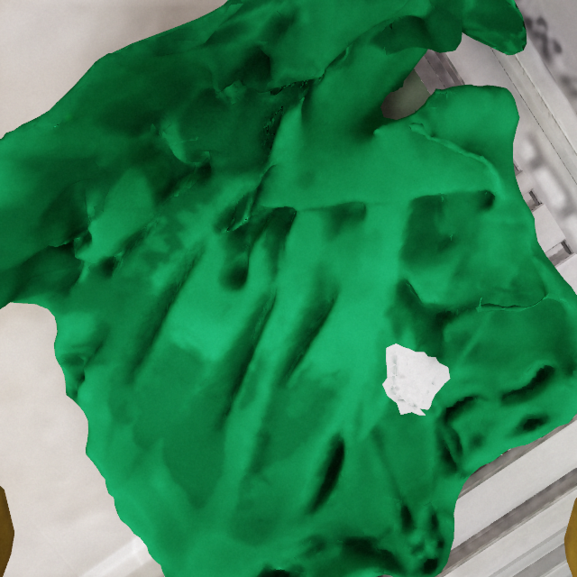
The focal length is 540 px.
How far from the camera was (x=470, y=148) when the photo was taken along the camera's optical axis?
0.207 meters

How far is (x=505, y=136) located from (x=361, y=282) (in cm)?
8.5

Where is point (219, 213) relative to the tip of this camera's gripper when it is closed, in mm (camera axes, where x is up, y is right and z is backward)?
(66, -26, -112)

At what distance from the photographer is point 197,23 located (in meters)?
0.124

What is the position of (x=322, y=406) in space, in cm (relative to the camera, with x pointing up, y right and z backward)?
(-5.0, 1.4, -23.0)

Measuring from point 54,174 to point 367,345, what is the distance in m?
0.134

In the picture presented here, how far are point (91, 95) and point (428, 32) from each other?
112 millimetres

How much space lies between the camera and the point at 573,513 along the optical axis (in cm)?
8.9

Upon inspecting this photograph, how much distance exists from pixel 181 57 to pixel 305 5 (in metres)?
0.037

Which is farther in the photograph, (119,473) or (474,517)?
(474,517)

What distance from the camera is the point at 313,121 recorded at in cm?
19.3

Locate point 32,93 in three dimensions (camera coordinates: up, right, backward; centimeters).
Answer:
(8.4, -11.0, -23.5)

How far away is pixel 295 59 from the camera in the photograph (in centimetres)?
15.2

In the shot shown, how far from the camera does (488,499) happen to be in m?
0.264

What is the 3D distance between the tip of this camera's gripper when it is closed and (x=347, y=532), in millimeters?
159

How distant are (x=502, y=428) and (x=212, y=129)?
0.154m

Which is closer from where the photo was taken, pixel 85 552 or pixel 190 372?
pixel 190 372

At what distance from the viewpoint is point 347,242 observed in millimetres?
218

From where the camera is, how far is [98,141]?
0.157m

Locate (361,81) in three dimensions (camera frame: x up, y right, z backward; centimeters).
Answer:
(7.7, 2.7, -20.2)

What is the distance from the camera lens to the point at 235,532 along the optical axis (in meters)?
0.224

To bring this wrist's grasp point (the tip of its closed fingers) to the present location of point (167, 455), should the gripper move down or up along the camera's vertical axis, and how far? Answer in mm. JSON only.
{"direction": "down", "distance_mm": 30}

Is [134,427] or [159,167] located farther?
[134,427]

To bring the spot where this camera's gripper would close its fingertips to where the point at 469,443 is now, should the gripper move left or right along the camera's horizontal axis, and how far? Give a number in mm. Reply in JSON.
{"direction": "right", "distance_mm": 71}

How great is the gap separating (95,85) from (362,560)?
202 millimetres

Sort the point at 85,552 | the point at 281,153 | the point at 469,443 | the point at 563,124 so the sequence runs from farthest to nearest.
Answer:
the point at 563,124 → the point at 85,552 → the point at 469,443 → the point at 281,153

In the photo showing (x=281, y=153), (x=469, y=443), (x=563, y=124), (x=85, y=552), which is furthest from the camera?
(x=563, y=124)
